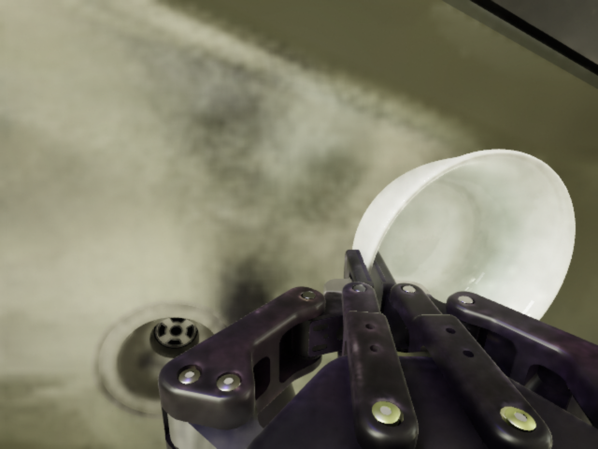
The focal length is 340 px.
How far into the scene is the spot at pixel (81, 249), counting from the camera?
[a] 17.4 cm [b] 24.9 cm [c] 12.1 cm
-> [b]
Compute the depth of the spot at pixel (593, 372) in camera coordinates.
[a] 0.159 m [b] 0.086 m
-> [b]
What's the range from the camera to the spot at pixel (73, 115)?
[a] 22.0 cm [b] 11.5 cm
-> [a]
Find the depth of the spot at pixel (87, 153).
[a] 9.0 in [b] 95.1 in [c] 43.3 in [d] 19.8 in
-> [a]
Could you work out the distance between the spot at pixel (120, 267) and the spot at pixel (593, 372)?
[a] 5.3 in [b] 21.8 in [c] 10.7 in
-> [c]
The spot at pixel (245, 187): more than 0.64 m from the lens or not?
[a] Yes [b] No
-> [b]
